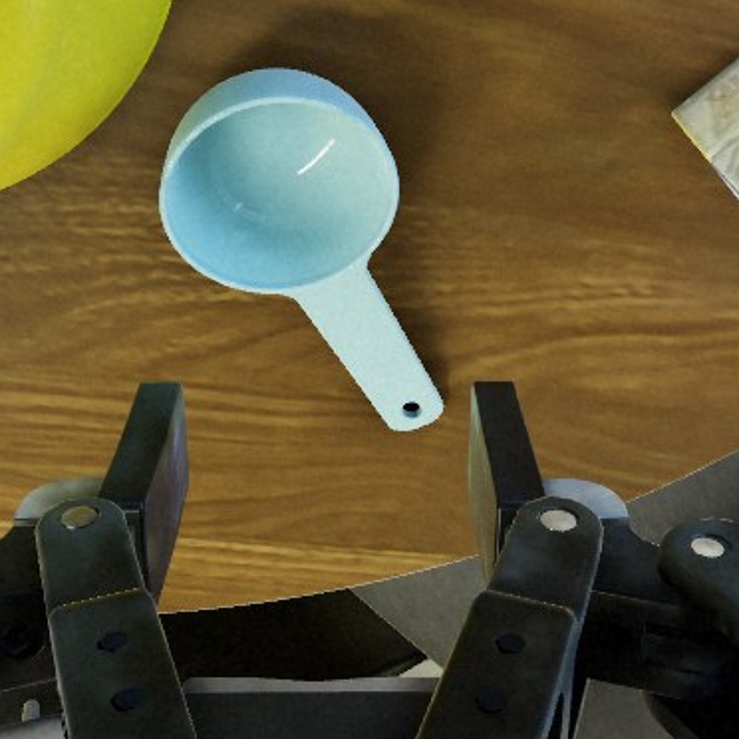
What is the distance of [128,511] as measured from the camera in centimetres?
16.1

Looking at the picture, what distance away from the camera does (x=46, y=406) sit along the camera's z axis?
35.5cm

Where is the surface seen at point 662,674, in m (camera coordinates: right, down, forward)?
(0.038, 0.040, 0.153)

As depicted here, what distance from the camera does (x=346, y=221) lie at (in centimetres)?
31.1

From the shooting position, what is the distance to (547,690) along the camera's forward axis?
12.1cm

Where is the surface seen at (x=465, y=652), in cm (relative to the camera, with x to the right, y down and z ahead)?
(1.0, 3.0, 12.5)

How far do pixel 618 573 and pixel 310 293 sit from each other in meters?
0.171

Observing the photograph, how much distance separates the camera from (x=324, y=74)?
0.996ft

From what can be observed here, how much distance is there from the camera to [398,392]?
14.02 inches

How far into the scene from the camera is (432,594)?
140.7 cm

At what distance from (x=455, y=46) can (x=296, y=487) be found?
0.529 ft

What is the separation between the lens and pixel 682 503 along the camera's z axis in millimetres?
1354

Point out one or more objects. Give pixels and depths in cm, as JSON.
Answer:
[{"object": "light blue measuring scoop", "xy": [273, 169], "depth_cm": 31.5}]
